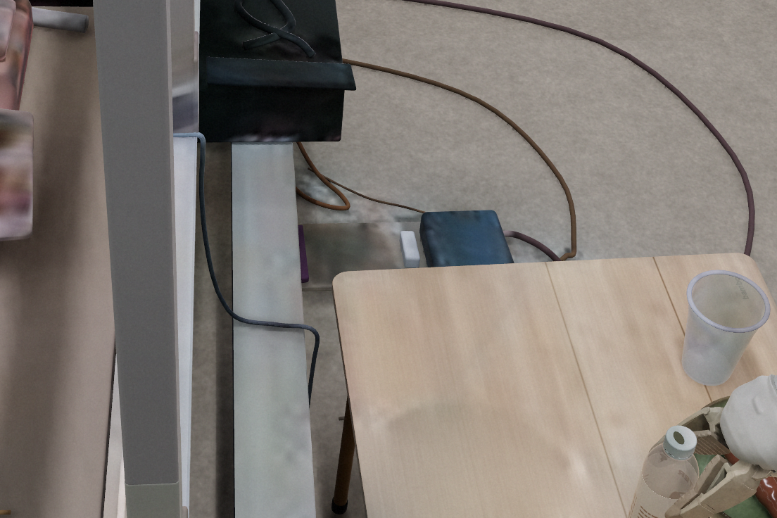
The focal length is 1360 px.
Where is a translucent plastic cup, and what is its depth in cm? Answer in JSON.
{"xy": [733, 312], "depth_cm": 174.3}
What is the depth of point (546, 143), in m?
2.792
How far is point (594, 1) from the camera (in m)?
3.224
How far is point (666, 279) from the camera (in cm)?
188.0
